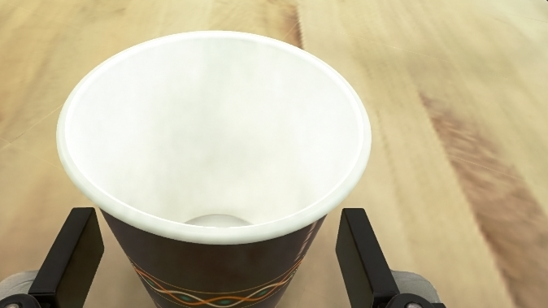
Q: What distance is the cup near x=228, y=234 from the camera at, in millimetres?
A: 85 mm
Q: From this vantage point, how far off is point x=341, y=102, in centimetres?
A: 13.0 cm
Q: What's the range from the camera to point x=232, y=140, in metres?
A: 0.174 m
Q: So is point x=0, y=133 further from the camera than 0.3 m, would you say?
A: Nope
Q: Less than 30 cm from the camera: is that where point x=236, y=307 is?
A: Yep
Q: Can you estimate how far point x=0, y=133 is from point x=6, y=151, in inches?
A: 0.8 in
